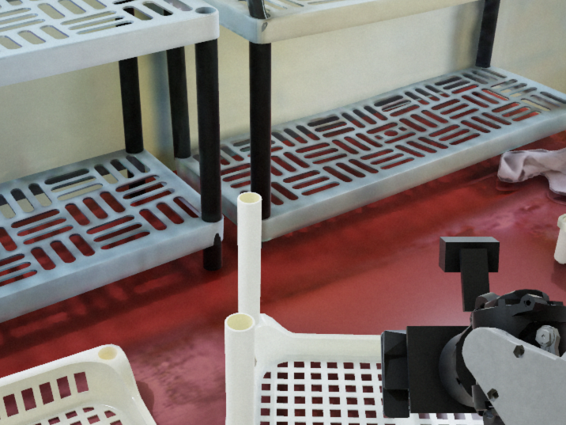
Tell me the distance from the camera to point <96, 40>. (in mm)
Answer: about 690 millimetres
Tell me the distance from the camera to the white basket at <321, 347>. (in mm)
Answer: about 753 millimetres
Tell me the distance from the camera to point <267, 334>. (in mm)
Answer: about 737 millimetres
